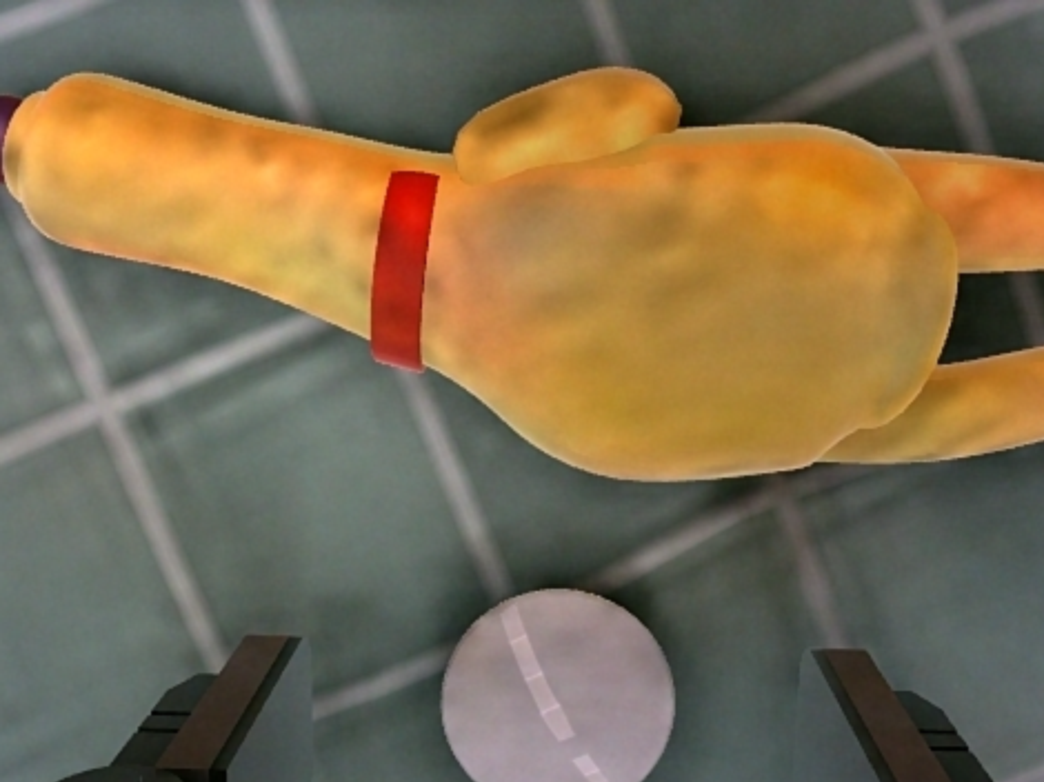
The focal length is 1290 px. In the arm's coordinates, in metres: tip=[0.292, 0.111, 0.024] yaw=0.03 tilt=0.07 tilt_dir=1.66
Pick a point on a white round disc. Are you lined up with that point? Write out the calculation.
White round disc: at (587, 689)
Spot straight below the gripper: (555, 704)
Error right in the picture ≈ 0.004 m
Error up in the picture ≈ 0.002 m
Picture right, in the arm's axes = (cos(yaw), sin(yaw)) = (cos(0.03), sin(0.03)) = (1.000, 0.030)
Picture up, in the arm's axes = (-sin(yaw), cos(yaw)) = (-0.030, 1.000)
Move = error right · picture right + error up · picture up = 0.004 · (1.000, 0.030) + 0.002 · (-0.030, 1.000) = (0.004, 0.002) m
Target = tip + move = (0.292, 0.111) + (0.004, 0.002) = (0.296, 0.113) m
Length of the move = √(0.004² + 0.002²) = 0.004 m
Lined up (within 0.02 m)? 0.004 < 0.02, so yes
